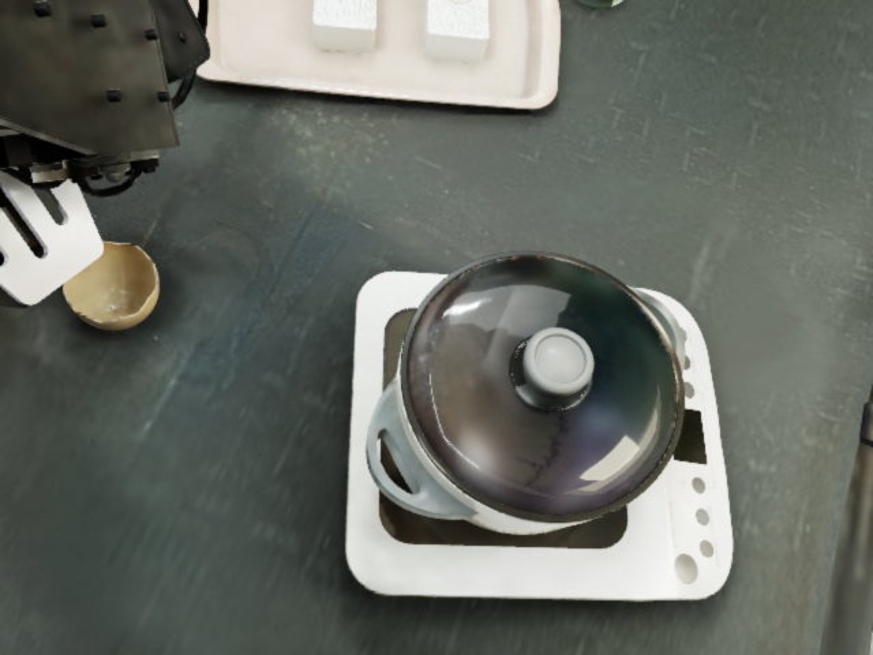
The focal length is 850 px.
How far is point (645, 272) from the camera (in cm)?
47.9
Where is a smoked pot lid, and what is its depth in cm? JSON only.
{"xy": [528, 344], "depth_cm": 32.1}
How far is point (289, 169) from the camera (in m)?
0.475
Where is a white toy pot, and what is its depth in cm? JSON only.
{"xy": [409, 461], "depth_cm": 33.2}
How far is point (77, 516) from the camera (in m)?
0.385
